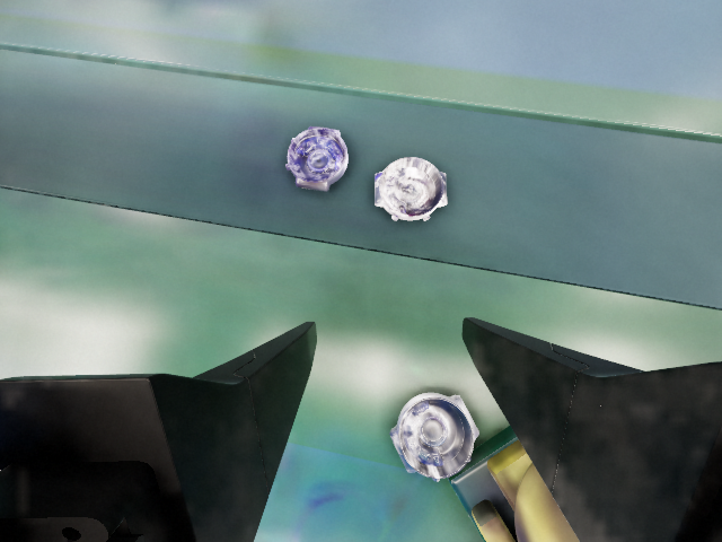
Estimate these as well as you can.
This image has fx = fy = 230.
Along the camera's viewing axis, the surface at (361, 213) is 6.9in out.
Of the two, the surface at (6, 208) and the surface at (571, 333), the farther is the surface at (6, 208).
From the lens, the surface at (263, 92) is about 7.6in away.
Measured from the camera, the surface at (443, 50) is 7.4in away.
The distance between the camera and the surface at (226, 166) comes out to 7.2in.
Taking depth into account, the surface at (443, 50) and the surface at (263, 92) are 6.0in apart.
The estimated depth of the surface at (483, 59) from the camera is 7.3in.
